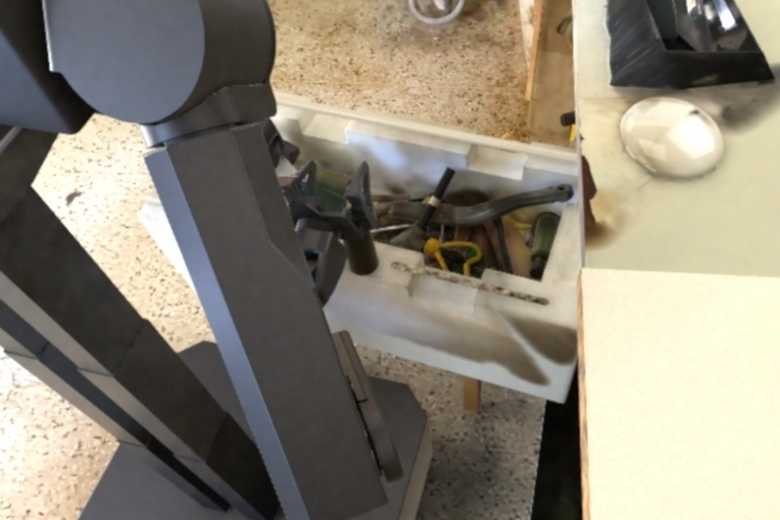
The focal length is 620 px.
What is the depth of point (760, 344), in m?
0.60
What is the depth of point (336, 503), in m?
0.51
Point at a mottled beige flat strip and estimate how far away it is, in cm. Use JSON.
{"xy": [513, 293], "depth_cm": 92.0}
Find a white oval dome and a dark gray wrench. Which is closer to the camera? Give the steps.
White oval dome: pixel (683, 142), depth ≈ 72.0 cm
Dark gray wrench: pixel (564, 193), depth ≈ 103.5 cm
Depths: 72.0 < 103.5
Closer to the camera: white oval dome
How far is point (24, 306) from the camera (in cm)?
55.5
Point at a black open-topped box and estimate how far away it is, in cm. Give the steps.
Position in the image: (657, 4)
Endpoints: (605, 26), (748, 26)
Size in the image = 748 - 605 = 143 px
Real size ≈ 18.4 cm
Distance = focal length × real size / size in the image = 620 × 18.4 / 143 = 79.8 cm
